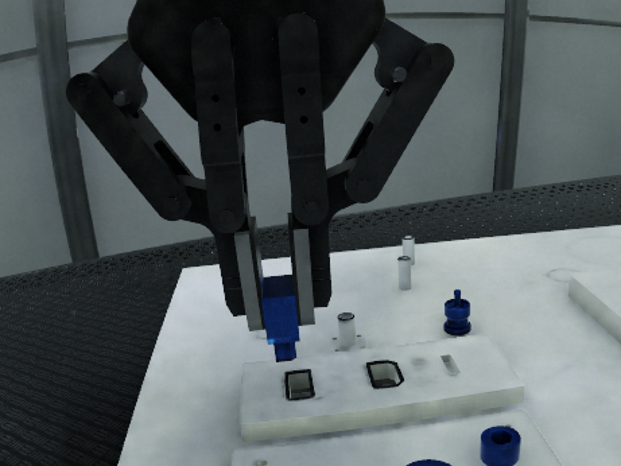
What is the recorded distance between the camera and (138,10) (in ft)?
0.608

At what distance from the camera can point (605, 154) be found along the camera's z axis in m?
1.543

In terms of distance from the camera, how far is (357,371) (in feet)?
0.859

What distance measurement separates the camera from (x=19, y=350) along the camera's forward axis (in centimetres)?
34.2

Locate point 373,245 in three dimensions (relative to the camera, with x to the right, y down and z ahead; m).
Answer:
(0.047, 0.010, 0.463)

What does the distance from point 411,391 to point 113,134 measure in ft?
0.491

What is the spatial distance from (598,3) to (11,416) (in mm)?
1531

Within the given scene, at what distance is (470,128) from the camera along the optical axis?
4.591 ft

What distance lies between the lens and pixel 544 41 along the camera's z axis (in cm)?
136.1

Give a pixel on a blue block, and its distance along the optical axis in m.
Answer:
[288,327], 0.219 m

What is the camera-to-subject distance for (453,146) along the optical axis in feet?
4.605

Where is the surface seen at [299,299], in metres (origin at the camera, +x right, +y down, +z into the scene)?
(-0.004, 0.023, 0.216)

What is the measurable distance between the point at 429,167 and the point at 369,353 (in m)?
1.176

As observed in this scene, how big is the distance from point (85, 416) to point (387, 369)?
0.143m

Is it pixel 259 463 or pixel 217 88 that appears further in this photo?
pixel 259 463

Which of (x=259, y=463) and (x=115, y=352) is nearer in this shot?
(x=259, y=463)

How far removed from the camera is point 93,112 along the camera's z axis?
0.630ft

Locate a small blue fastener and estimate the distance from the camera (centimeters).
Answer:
[500,439], 18.0 centimeters
